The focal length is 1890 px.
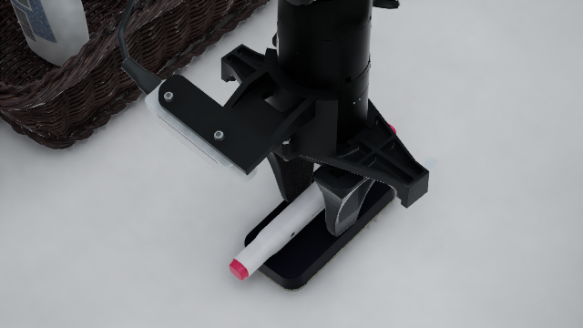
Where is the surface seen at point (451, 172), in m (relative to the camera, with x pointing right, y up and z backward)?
(0.111, -0.006, -1.311)

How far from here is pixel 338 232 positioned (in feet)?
4.116

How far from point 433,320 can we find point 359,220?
86 mm

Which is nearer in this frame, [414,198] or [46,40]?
[414,198]

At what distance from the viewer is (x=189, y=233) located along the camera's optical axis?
1.305 metres

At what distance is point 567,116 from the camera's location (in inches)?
52.26

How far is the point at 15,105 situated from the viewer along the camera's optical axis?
1263 mm

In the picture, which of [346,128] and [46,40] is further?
[46,40]

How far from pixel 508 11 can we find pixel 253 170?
0.319 meters

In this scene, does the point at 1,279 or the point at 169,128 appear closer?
the point at 169,128

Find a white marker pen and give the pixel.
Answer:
(287, 230)

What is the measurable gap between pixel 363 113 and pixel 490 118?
17.4 centimetres

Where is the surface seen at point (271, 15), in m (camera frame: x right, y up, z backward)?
(-0.015, 0.110, -1.410)

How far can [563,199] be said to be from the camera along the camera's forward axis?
1288mm

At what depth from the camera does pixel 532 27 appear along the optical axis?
1376 mm

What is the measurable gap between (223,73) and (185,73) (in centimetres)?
14.5

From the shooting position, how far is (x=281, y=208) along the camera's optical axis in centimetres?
128.5

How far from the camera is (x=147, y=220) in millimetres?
1315
